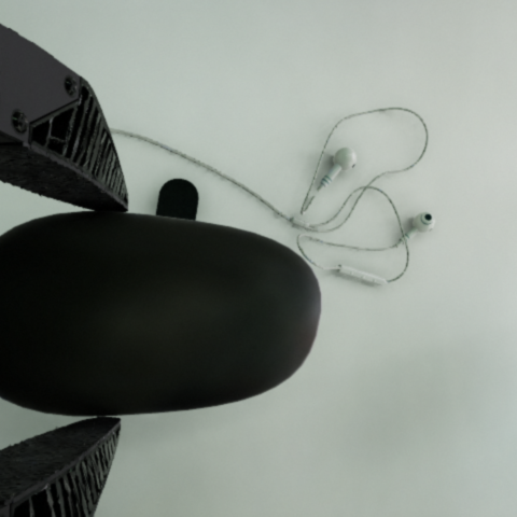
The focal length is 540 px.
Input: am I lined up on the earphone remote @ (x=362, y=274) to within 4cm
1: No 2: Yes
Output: 1
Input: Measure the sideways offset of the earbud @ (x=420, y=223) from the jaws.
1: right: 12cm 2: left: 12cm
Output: 1
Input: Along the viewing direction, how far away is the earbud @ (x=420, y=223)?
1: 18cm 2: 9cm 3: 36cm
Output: 3
